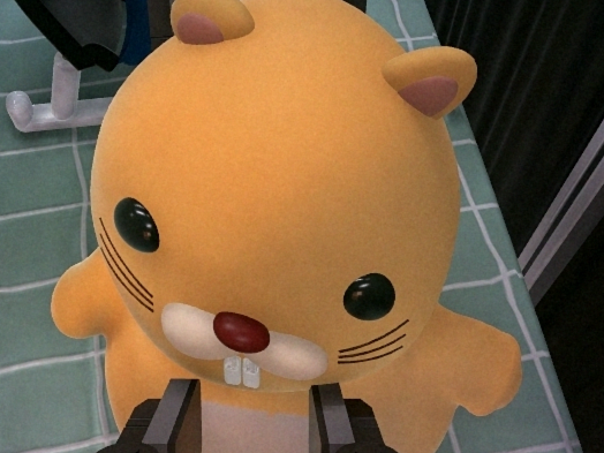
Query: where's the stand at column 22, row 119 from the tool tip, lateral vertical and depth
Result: 4.8 inches left / 2.6 inches up / 8.1 inches forward
